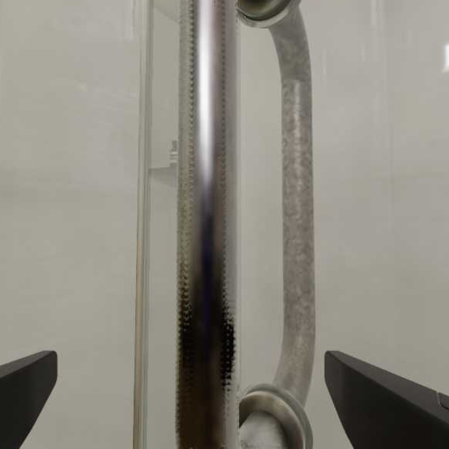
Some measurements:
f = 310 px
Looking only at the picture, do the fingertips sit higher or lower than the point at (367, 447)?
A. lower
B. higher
B
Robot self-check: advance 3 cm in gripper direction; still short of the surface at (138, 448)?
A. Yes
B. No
A
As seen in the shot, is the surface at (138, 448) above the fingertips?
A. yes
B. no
B
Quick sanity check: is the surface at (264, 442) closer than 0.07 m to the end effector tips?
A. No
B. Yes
B
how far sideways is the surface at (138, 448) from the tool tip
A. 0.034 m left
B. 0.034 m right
A
